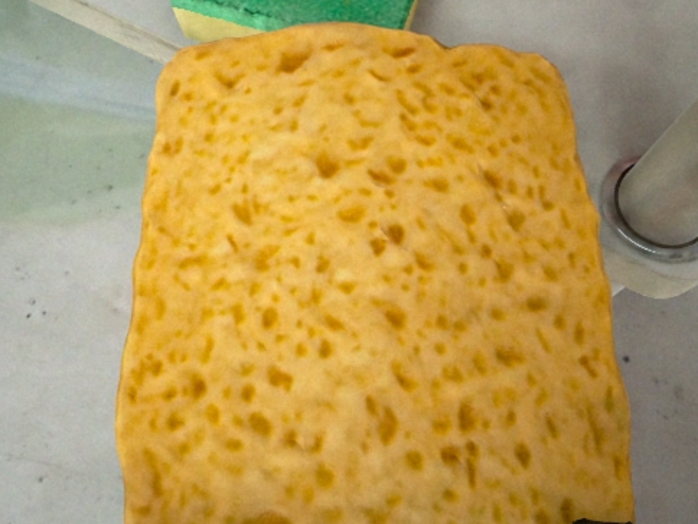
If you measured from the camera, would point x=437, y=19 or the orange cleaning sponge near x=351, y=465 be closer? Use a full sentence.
Comparing point x=437, y=19 with the orange cleaning sponge near x=351, y=465, the nearer to the camera is the orange cleaning sponge near x=351, y=465.
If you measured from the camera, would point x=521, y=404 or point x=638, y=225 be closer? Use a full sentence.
Comparing point x=521, y=404 with point x=638, y=225, the nearer to the camera is point x=521, y=404.
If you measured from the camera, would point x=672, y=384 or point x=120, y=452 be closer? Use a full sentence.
Comparing point x=672, y=384 with point x=120, y=452, the nearer to the camera is point x=120, y=452.
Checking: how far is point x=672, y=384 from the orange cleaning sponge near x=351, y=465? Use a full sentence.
The estimated distance from the orange cleaning sponge near x=351, y=465 to point x=672, y=384 is 7.3 inches.
